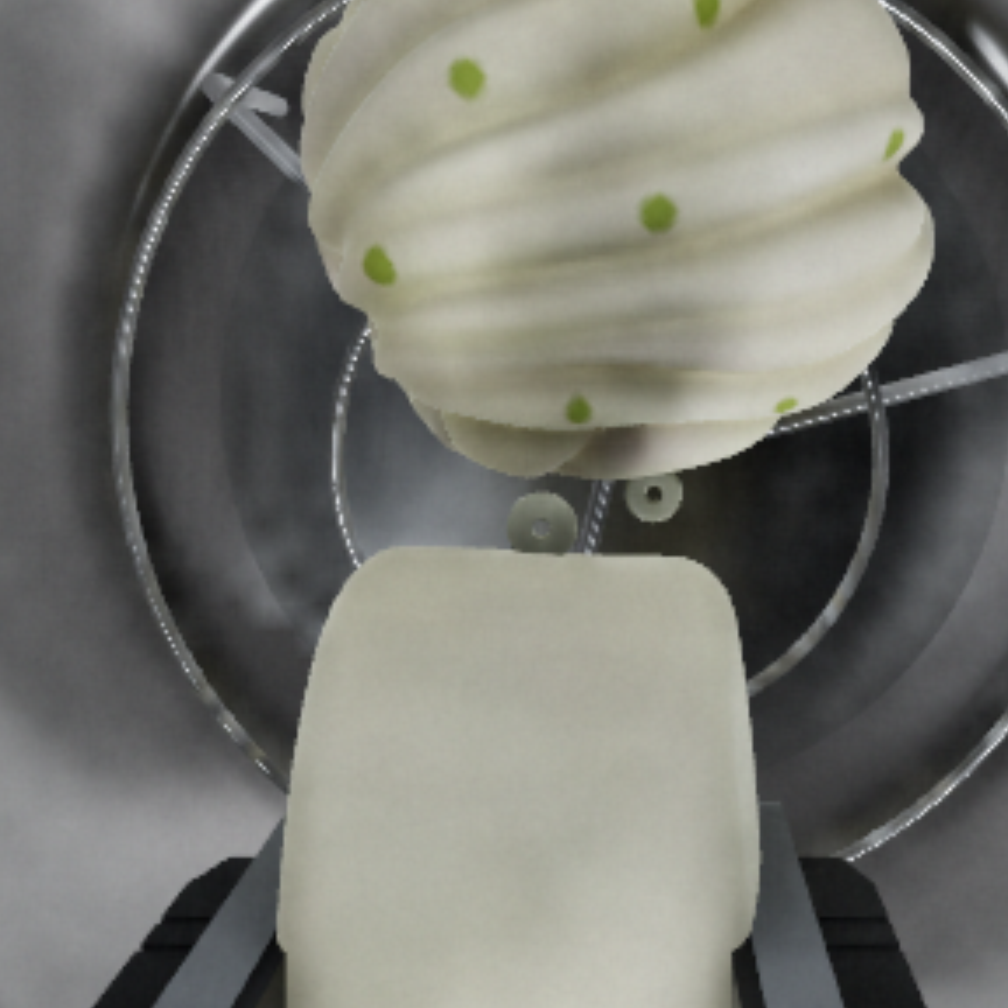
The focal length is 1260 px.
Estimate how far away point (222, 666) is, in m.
0.176
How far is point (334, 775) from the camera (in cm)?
8.7
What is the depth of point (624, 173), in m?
0.098
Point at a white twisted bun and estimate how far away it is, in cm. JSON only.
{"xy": [691, 225], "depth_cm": 9.9}
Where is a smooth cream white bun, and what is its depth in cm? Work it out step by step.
Position in the image: (568, 841)
Edges: (280, 894), (755, 894)
Span in pixels = 755 − 280 = 475 px
Real span ≈ 3.3 cm
Depth = focal length × real span / span in pixels = 1260 × 3.3 / 475 = 8.8 cm
